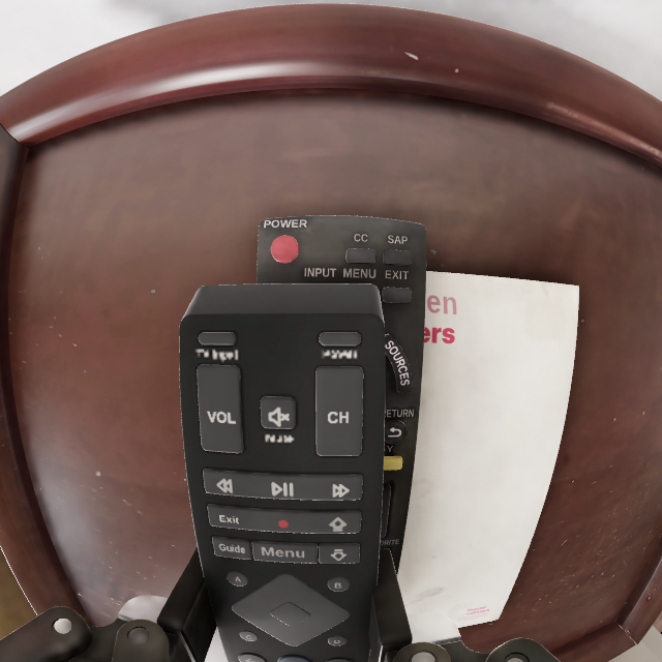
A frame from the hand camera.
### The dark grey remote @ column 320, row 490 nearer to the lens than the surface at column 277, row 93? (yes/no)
Yes

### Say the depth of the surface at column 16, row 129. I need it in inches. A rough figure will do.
4 inches, roughly.

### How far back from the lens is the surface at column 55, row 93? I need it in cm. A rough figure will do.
I'd estimate 10 centimeters.

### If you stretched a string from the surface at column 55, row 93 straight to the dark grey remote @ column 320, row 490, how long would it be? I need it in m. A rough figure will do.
Close to 0.21 meters.

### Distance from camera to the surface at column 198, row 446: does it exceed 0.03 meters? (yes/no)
Yes

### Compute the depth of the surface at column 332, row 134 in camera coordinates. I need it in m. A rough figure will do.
Roughly 0.12 meters.

